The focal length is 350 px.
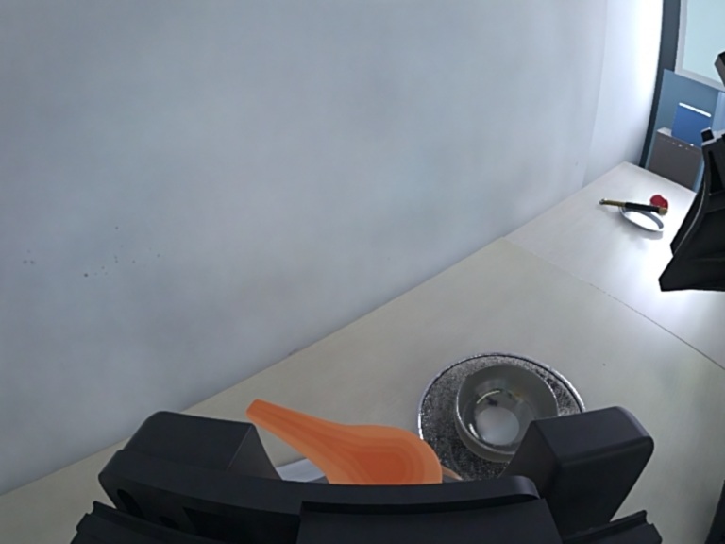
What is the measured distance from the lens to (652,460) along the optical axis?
344mm

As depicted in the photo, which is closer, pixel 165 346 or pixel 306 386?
pixel 165 346

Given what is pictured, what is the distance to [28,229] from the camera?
9.46 inches

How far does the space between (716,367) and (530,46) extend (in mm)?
775

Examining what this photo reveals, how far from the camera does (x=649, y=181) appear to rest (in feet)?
4.213

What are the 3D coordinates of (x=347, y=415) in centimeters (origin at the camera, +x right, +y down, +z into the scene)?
(-2.1, 20.1, 47.1)

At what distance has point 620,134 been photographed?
128.6 cm

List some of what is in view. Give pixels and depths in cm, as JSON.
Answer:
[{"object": "large silver container", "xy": [422, 408], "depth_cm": 39.7}]

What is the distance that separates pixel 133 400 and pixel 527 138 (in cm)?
92.3

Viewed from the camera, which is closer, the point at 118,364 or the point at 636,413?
the point at 118,364

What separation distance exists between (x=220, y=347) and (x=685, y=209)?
68.21 inches

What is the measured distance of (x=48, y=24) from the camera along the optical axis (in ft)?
0.551

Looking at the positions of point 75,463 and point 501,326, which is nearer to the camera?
point 75,463

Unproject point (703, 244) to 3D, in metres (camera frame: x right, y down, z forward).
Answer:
(0.239, -0.020, 0.166)

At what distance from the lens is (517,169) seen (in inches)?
29.94

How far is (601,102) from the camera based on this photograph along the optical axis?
970 mm

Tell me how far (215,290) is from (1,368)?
0.314 m

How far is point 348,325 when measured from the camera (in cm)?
61.8
